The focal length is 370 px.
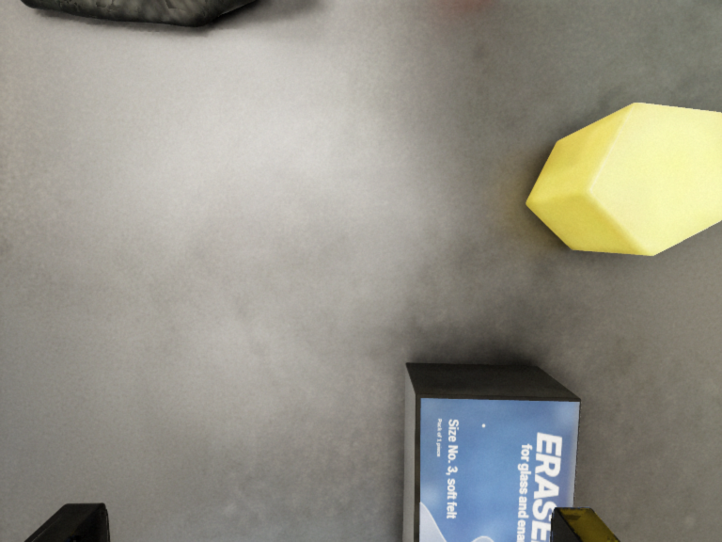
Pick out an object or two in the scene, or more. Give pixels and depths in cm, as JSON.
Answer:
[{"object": "yellow block", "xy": [667, 157], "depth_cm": 9.6}]

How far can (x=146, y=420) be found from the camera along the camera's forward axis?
0.492 ft

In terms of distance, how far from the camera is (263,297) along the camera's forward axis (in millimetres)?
144

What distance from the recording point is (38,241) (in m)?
0.144

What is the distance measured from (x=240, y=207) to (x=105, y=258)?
0.057 meters

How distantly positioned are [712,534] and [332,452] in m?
0.158

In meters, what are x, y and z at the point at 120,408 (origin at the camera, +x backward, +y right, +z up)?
(-0.150, -0.098, -0.056)

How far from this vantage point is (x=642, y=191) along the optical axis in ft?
0.319

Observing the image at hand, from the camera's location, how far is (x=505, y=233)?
0.139 metres

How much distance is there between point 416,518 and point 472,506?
0.72 inches

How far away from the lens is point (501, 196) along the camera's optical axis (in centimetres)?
13.8

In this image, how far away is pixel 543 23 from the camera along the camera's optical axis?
0.432 feet

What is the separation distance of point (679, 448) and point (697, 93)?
136 millimetres

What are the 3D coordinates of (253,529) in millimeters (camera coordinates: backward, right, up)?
(-154, -45, -108)

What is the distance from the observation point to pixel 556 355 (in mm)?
143
